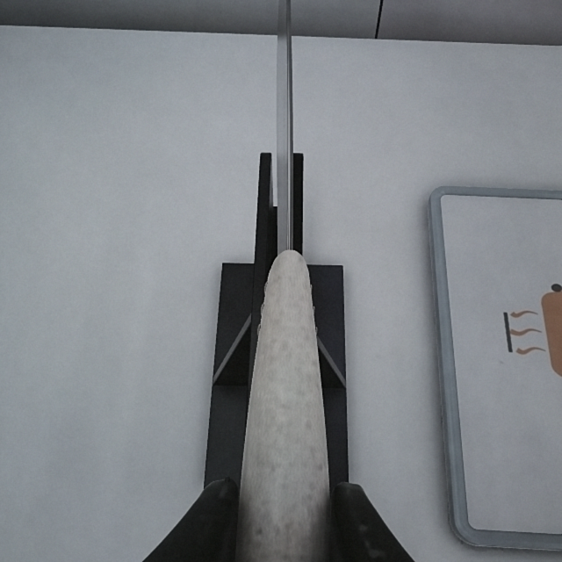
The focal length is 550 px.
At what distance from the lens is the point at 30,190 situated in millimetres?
390

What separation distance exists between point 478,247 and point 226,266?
165 millimetres

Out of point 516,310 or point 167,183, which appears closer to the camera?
point 516,310

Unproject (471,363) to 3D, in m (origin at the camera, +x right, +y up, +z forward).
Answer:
(0.112, -0.049, 0.322)

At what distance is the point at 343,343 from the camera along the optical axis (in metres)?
0.33

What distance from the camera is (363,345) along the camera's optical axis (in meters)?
0.34

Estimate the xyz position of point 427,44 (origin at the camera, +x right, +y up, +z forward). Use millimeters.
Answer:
(121, 196, 453)

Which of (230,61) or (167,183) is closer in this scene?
(167,183)

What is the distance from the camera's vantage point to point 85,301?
35.2 centimetres

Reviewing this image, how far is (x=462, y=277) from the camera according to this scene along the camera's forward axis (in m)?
0.35

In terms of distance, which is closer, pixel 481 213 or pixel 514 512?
pixel 514 512

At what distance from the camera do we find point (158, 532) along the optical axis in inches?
11.53

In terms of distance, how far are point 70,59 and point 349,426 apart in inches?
14.33

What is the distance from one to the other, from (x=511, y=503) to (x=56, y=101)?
41.7cm

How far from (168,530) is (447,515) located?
151mm

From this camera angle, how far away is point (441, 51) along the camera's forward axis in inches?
17.69

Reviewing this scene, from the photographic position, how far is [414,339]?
0.34 m
